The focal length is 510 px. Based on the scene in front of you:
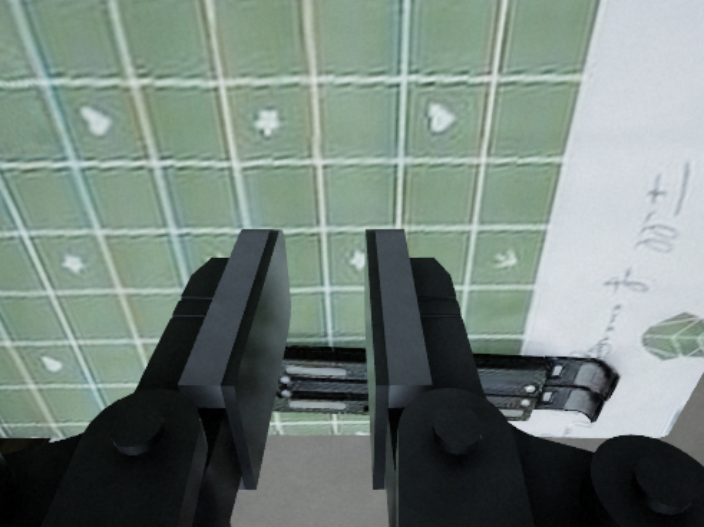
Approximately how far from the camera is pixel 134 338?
395mm

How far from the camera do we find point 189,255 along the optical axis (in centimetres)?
34.8

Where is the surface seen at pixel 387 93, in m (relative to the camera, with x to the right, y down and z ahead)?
(0.020, -0.095, 0.282)

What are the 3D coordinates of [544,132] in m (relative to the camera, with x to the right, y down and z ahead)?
(0.112, -0.077, 0.294)

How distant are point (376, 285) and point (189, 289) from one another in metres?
0.03

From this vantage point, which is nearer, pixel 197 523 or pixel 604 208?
pixel 197 523

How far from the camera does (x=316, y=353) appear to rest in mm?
390

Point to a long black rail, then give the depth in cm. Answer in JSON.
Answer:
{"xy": [515, 394], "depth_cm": 40.6}

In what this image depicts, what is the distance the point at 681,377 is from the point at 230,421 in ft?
1.52

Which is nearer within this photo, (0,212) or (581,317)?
(0,212)

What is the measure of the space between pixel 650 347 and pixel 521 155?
20.9 cm

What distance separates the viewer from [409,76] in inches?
10.87

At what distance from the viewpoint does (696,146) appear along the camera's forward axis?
0.980 feet

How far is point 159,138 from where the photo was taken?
298 millimetres

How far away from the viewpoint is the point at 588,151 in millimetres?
301

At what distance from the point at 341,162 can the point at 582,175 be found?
14.9 cm

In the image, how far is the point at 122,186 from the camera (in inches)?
12.50

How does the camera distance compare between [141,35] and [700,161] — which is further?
[700,161]
